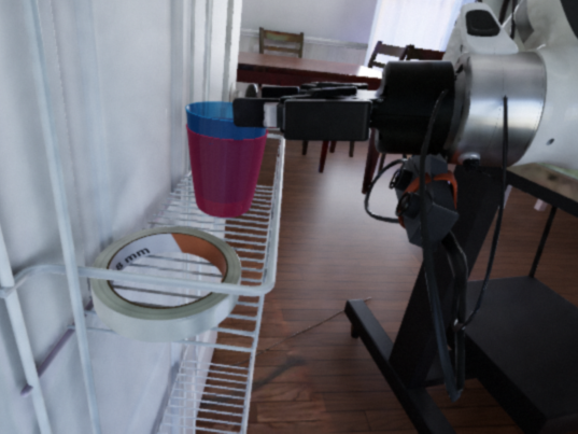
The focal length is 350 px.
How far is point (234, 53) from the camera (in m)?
0.722
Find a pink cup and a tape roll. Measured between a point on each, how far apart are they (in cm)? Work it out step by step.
Pink cup: pixel (231, 177), depth ~ 32.0 cm
Tape roll: pixel (201, 311), depth ~ 21.2 cm
Offset across the image ~ 8.8 cm
Depth offset = 32.0 - 21.2 = 10.8 cm
Straight-line distance = sqrt(offset across the image**2 + depth offset**2) = sqrt(8.8**2 + 10.8**2) = 13.9 cm
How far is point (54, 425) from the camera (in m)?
0.221
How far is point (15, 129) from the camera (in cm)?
15.6
